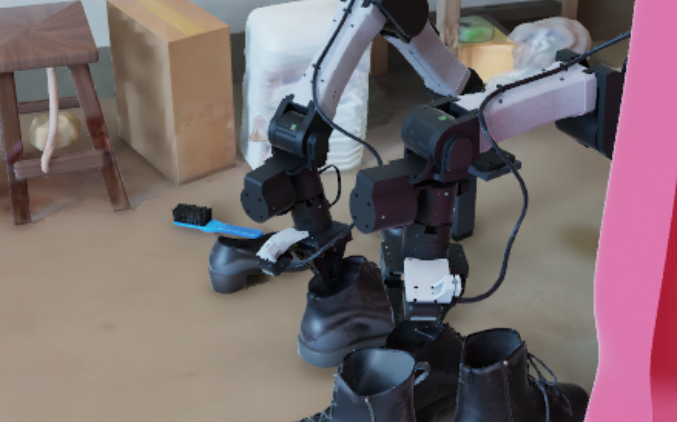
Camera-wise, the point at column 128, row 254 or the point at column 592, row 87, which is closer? the point at column 592, row 87
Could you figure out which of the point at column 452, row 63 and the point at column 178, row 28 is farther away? the point at column 178, row 28
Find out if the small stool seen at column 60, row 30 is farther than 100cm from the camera yes
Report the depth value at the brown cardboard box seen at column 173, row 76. 235cm
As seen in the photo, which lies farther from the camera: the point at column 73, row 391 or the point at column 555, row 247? the point at column 555, row 247
